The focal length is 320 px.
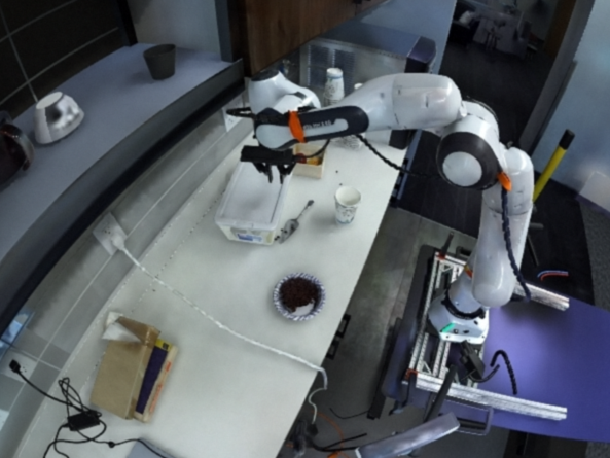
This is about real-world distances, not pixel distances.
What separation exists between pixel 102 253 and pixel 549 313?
1.552 meters

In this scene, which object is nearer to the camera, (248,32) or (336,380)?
(248,32)

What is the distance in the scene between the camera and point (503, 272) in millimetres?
581

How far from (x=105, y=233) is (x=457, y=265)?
113.9 cm

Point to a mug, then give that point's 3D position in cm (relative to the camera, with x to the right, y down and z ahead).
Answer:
(2,152), at (-37.1, -9.5, 25.4)

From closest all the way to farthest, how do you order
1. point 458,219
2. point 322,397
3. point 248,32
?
1. point 248,32
2. point 322,397
3. point 458,219

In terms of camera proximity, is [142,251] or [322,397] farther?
[322,397]

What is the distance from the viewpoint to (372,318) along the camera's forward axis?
1.772 m

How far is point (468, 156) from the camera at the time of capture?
17.58 inches

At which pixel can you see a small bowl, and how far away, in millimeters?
(47,125), 316 millimeters

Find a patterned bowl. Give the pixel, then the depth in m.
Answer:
(306,313), 0.897 m

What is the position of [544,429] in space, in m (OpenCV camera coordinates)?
(0.801, 0.669, 0.688)

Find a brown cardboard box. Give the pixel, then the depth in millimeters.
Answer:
(129, 362), 695 millimeters

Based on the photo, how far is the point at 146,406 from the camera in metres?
0.669

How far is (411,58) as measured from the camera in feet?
3.367

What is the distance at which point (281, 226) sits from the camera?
3.579 feet

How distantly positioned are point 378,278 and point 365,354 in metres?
0.502

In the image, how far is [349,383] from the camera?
1541 mm

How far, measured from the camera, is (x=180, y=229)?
101.1cm

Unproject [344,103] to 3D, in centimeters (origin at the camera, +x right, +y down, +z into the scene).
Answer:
(7.1, -23.0, 54.5)

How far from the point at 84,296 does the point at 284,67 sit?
1.155 metres
